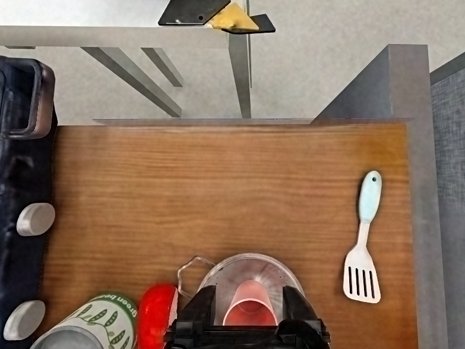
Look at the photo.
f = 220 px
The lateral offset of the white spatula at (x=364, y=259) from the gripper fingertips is 11.7 cm to the right.
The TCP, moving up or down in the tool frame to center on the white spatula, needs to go 1.5 cm up.
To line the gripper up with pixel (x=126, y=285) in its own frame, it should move 12.6 cm to the left and 1.1 cm down.
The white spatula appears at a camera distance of 22.6 cm.
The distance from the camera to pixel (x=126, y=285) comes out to 22.8 cm.
